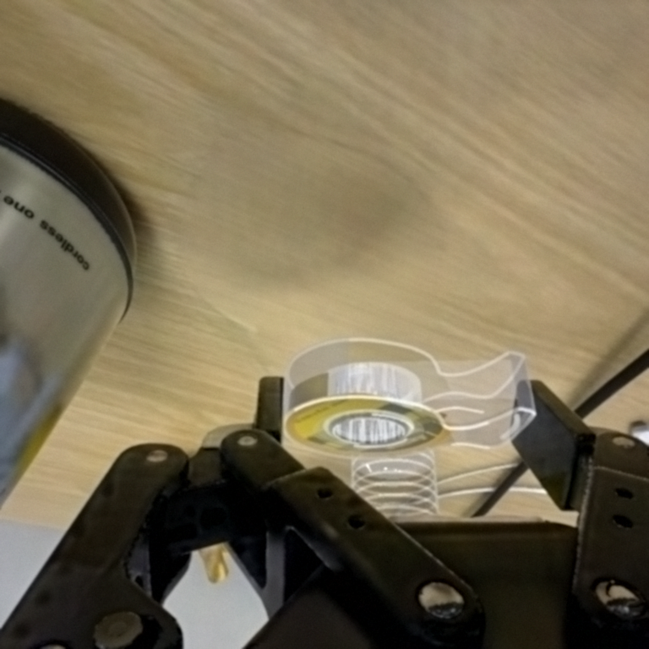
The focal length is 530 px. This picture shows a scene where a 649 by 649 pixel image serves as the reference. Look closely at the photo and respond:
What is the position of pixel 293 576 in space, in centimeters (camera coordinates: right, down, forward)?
(-0.6, 4.6, 9.8)

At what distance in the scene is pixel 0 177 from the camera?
0.182m

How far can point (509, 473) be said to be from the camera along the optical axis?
0.432m

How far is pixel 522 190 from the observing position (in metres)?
0.229

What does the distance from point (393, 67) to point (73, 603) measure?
0.185 meters

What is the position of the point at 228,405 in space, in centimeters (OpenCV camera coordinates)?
(-6.7, 5.7, 37.5)

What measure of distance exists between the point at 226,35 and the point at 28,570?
63.4 centimetres

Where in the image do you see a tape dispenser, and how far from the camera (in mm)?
[393,378], 156 mm

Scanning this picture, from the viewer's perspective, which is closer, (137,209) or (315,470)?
(315,470)

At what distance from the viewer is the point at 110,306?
22.5 centimetres

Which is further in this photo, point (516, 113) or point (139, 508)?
point (516, 113)

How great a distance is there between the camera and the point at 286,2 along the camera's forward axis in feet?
0.577

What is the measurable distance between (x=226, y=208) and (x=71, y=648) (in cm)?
19.9

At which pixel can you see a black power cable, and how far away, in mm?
[613,383], 312 mm

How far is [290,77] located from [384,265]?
0.103 m

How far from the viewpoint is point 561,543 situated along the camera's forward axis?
0.300ft

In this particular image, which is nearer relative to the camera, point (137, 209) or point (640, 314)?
point (137, 209)

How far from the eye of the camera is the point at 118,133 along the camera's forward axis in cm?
21.5

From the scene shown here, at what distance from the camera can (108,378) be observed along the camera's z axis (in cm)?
35.3
